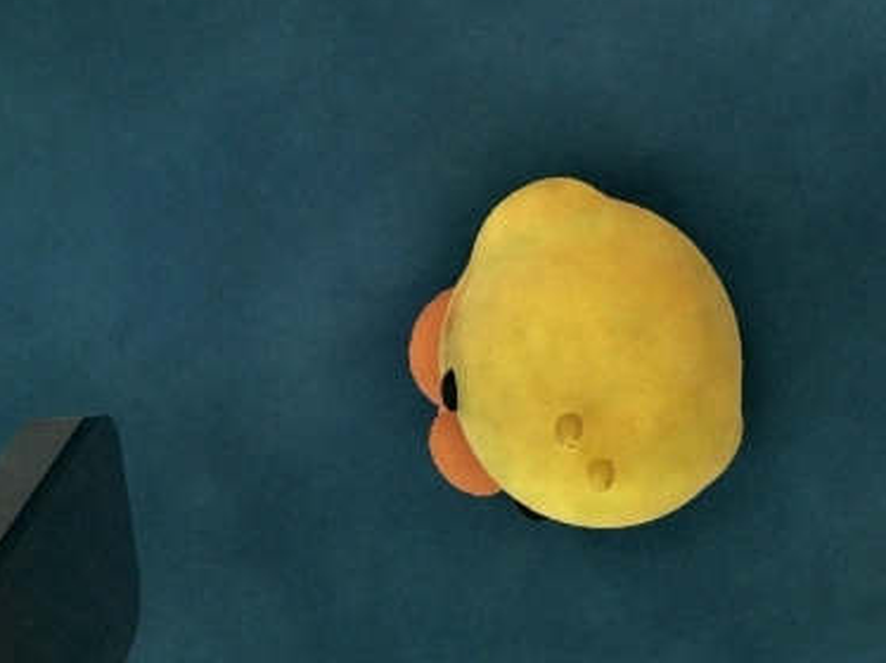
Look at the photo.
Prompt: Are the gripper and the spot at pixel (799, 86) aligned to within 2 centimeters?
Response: Nope

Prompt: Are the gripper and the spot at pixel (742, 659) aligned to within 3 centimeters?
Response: Nope

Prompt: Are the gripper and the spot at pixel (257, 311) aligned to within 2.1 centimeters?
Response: Nope

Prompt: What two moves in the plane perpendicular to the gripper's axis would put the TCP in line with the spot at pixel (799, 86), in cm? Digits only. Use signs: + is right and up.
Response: [2.3, 3.1]

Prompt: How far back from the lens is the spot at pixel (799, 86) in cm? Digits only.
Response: 16.5

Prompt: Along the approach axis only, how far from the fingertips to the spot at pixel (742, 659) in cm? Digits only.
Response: 2.4

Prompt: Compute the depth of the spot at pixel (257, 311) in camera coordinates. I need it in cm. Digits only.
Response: 17.2

